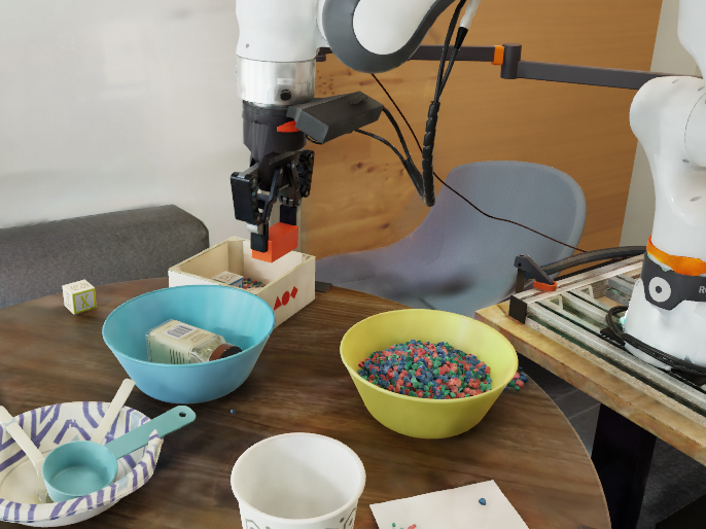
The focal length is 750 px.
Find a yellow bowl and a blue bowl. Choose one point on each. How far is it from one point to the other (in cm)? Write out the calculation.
Yellow bowl: at (435, 322), depth: about 82.4 cm
Blue bowl: at (237, 326), depth: about 85.2 cm
Gap in the image plane: about 22.4 cm
Depth gap = 85.2 - 82.4 = 2.8 cm
Straight-line distance = sqrt(gap in the image plane^2 + depth gap^2) = sqrt(22.4^2 + 2.8^2) = 22.6 cm
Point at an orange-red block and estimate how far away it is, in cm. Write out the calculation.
Pixel: (283, 235)
Opposite edges: (252, 256), (298, 228)
Apparent span = sqrt((298 - 252)^2 + (256 - 228)^2) = 54 px
Real span: about 6.8 cm
Depth = focal length * real span / apparent span = 750 * 6.8 / 54 = 94.4 cm
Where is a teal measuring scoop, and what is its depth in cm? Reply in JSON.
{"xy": [87, 474], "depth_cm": 62.3}
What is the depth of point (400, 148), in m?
2.788
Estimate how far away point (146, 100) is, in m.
2.168
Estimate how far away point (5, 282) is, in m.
1.743
